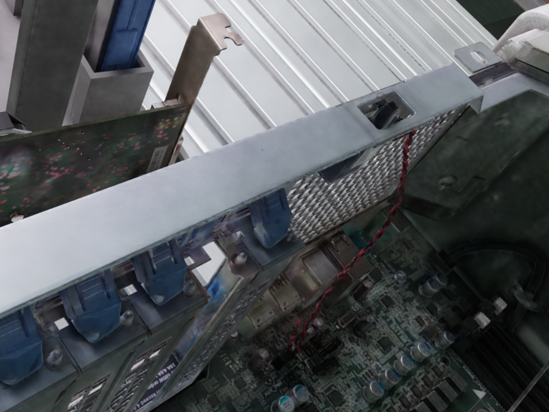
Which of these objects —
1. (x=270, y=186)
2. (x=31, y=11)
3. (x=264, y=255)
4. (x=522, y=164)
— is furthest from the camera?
(x=522, y=164)

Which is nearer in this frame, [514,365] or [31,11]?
[31,11]

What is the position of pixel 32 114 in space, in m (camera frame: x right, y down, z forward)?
(-0.116, -0.044, 0.306)

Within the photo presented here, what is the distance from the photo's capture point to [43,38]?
0.271m

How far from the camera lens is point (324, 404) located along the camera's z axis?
0.982ft

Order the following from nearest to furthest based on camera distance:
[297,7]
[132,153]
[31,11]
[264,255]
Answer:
[264,255] < [31,11] < [132,153] < [297,7]

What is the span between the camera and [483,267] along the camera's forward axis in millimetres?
377

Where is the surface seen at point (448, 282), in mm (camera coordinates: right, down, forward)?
(103, 45, 380)

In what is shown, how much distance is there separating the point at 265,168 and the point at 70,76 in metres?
0.177

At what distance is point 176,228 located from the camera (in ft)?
0.444

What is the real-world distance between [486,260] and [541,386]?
0.244 ft

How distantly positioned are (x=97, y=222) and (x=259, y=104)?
327mm

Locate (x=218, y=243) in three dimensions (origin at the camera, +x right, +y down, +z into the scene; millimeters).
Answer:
(-17, 11, 193)

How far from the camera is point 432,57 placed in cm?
58.2

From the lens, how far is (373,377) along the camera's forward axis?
0.319 meters

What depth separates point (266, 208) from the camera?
18.8 cm

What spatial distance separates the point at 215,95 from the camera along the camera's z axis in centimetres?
43.3

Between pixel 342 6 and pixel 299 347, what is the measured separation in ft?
1.219

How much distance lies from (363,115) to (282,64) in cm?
30.9

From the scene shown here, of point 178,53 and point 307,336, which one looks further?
point 178,53

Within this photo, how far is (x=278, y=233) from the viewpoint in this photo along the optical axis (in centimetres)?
19.1

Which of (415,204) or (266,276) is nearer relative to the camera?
(266,276)

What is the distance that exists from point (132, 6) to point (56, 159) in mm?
98
